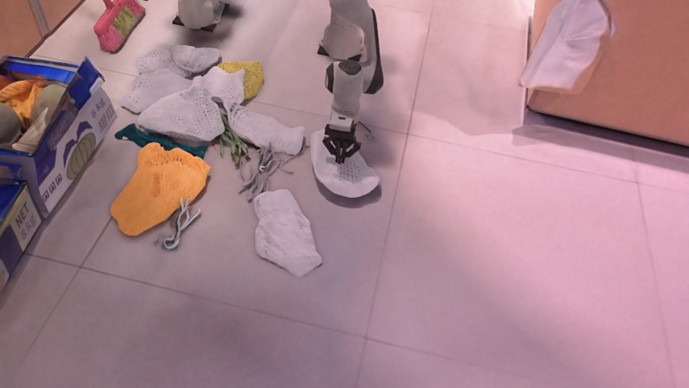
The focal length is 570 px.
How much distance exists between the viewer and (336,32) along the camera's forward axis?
216.1cm

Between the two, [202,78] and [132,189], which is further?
[202,78]

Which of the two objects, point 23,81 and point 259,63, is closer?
point 23,81

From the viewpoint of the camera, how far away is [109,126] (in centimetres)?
188.0

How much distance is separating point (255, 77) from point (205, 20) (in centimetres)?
40.9

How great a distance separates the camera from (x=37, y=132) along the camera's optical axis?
169.6cm

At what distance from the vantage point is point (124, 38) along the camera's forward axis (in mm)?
2172

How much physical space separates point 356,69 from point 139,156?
2.444ft

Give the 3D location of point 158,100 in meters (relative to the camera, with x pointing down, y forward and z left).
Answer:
(-0.320, 1.924, 0.639)

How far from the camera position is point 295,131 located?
189.8cm

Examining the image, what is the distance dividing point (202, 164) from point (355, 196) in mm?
489

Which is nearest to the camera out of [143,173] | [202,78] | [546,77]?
[143,173]

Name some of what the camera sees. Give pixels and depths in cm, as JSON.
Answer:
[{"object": "white foam fruit net", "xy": [359, 188], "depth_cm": 175.1}, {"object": "white bag", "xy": [572, 27], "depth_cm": 173.9}, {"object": "orange foam fruit net", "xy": [139, 213], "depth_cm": 161.9}]

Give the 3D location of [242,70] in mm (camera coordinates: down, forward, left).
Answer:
(-452, 2062, 373)

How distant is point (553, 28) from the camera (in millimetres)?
1793

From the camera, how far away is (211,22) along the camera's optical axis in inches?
90.07

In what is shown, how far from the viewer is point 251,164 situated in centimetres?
181.5

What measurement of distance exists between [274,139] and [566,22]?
0.985 meters
